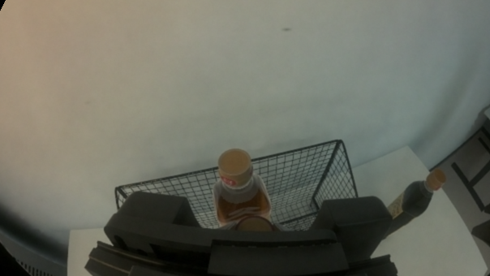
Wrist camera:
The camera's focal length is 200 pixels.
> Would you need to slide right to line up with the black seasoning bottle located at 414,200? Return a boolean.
true
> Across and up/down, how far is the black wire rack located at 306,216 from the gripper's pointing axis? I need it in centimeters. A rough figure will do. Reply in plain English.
The in-plane displacement from the gripper axis to the black wire rack located at 306,216 amounts to 7 cm to the right and 7 cm down.
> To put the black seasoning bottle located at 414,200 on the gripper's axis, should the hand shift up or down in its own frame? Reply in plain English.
To aim directly at the black seasoning bottle located at 414,200, the end effector must shift, in its own frame, down.
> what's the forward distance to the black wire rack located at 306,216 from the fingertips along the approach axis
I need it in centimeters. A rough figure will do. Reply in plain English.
Ignoring sideways offset, the black wire rack located at 306,216 is ahead of the fingertips along the gripper's pointing direction by 8 cm.
